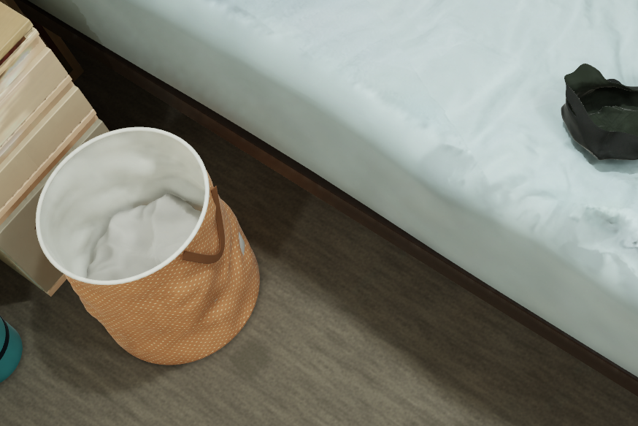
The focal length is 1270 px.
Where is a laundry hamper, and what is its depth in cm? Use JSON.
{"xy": [141, 213], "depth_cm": 301.9}
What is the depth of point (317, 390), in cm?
295.7
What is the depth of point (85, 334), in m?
3.102
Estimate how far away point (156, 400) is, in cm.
300.1
